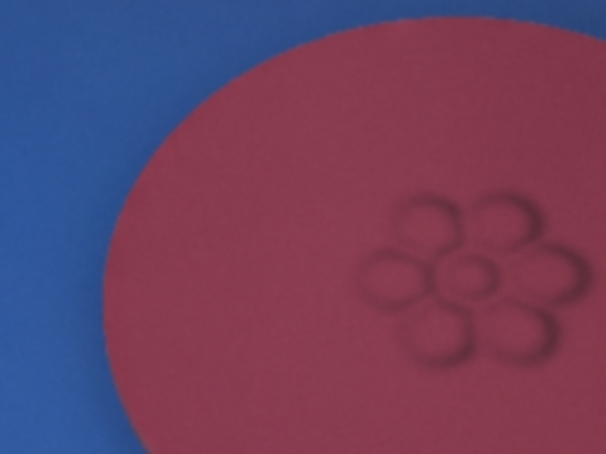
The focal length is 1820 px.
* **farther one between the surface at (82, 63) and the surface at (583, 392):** surface at (82, 63)
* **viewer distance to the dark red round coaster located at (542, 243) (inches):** 9
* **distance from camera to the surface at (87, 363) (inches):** 9
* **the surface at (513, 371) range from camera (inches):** 8
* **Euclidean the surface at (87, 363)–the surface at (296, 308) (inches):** 1
